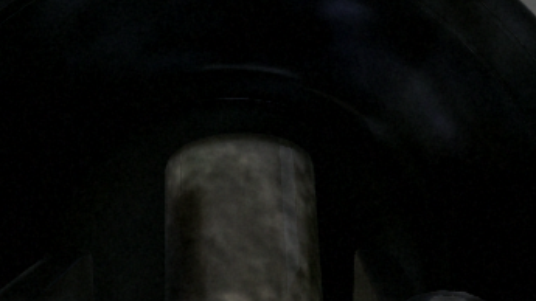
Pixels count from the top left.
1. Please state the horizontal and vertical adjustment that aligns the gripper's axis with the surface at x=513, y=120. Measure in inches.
Right 2.5 inches, up 1.3 inches
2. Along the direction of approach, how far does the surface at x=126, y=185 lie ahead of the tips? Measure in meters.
0.070 meters
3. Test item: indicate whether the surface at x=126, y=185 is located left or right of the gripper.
Left
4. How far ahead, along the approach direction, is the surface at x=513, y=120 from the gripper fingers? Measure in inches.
1.3 inches
